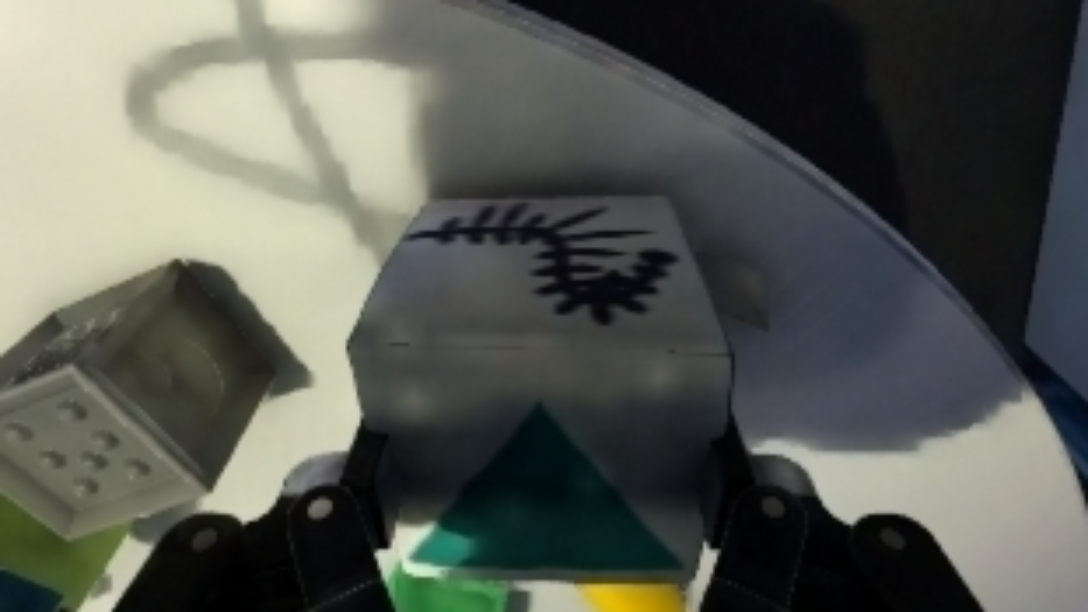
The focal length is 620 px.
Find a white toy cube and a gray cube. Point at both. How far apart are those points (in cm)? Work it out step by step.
White toy cube: pixel (599, 382), depth ≈ 12.1 cm
Gray cube: pixel (166, 372), depth ≈ 18.3 cm
Offset in the image plane ≈ 12.4 cm
Depth offset = 18.3 − 12.1 = 6.2 cm
Distance = √(offset in the image plane² + depth offset²) = √(12.4² + 6.2²) = 13.9 cm
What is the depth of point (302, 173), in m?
0.186
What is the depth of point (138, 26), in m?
0.164
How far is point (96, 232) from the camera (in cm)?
19.6
